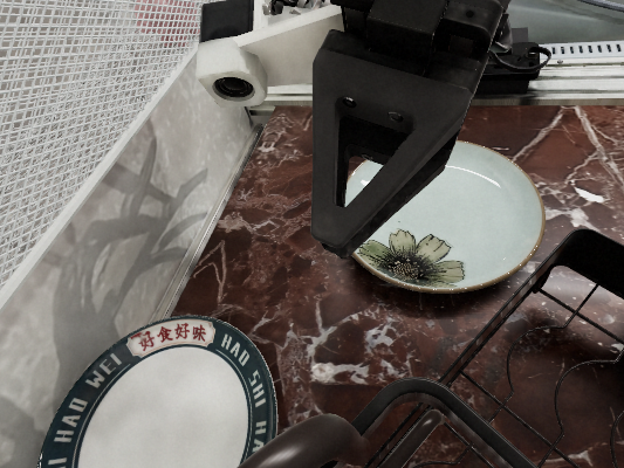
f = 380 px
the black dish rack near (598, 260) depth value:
274mm.
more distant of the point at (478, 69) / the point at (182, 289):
The point at (182, 289).
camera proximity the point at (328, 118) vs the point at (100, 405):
The point at (328, 118).
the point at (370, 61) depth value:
157mm.
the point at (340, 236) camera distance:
161mm.
